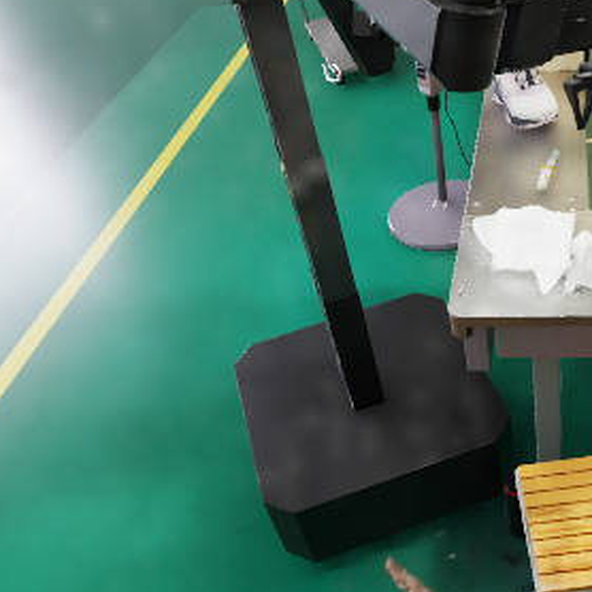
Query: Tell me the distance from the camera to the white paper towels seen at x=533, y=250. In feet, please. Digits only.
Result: 4.2
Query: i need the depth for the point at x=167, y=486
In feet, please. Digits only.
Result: 7.1
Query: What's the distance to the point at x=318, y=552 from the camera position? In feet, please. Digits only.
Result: 5.8
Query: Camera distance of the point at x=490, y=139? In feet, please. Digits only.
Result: 5.4
